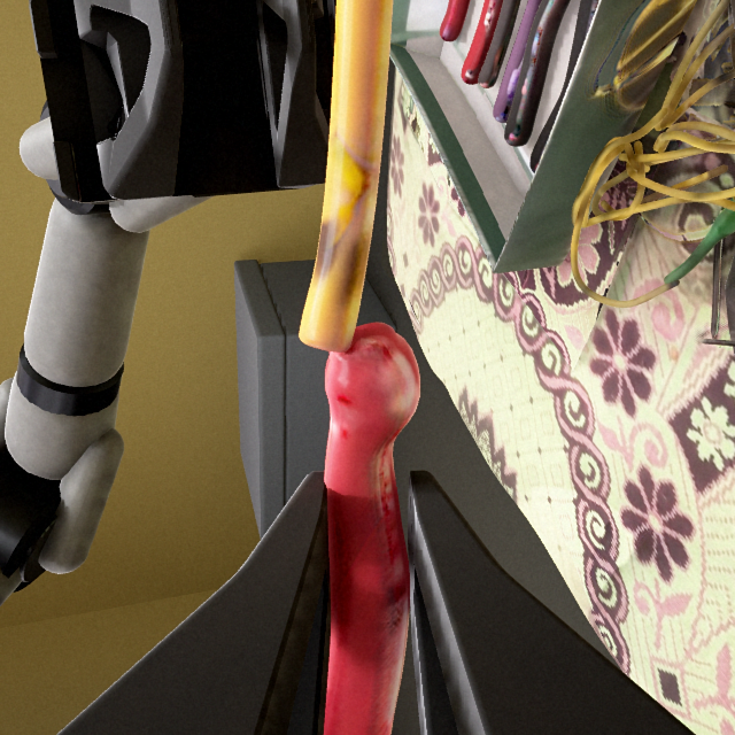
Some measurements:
Could you work out the distance between the black handled pliers at column 542, row 44 and the point at column 295, row 663, in centimeters? 40.6 cm.
Distance from camera to the black handled pliers at column 542, row 44 minus distance to the screwdriver at column 360, row 656: what is it, in centimeters? 29.7 cm.
Quick sanity check: the point at column 530, row 374 more than 20 cm out from the camera? Answer yes or no. Yes.
I need to know which of the point at column 383, row 117 and the point at column 187, row 652 is farther from the camera. The point at column 383, row 117.
Is the point at column 565, row 654 at less than 3 cm from the camera? Answer yes or no. No.
